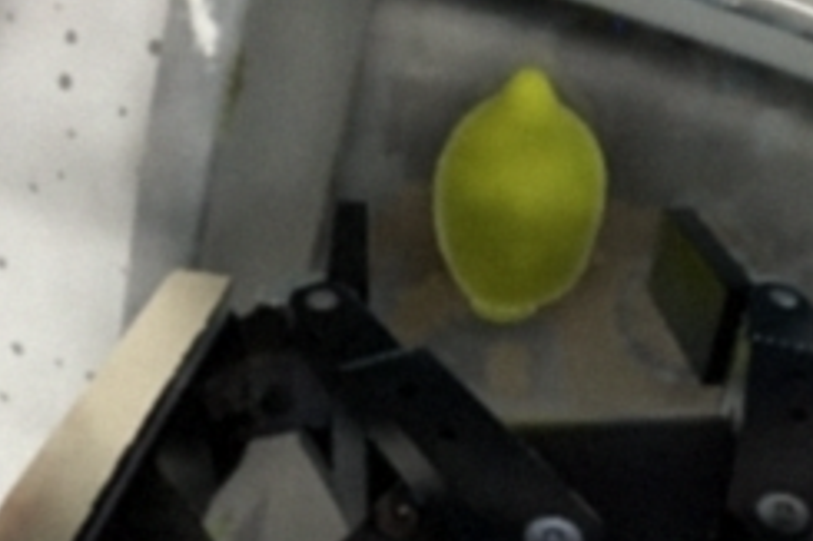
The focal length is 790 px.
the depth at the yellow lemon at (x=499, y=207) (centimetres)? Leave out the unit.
16.0
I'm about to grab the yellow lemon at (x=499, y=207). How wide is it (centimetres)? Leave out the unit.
4.3
